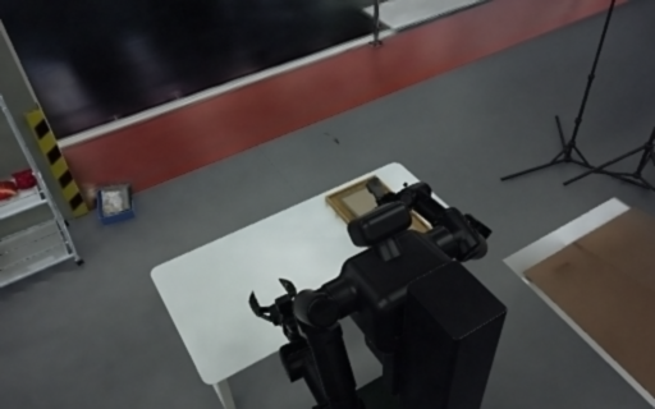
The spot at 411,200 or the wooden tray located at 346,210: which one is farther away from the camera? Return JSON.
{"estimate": "wooden tray located at 346,210"}
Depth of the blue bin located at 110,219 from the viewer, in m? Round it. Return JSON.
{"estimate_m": 3.6}
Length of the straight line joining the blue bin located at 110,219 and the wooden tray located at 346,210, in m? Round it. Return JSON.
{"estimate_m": 1.8}
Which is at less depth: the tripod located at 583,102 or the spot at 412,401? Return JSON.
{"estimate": "spot at 412,401"}
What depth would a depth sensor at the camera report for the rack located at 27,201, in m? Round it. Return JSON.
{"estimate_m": 3.1}
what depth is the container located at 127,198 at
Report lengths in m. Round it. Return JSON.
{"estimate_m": 3.7}
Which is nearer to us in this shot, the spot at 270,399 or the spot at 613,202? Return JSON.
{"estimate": "spot at 270,399"}
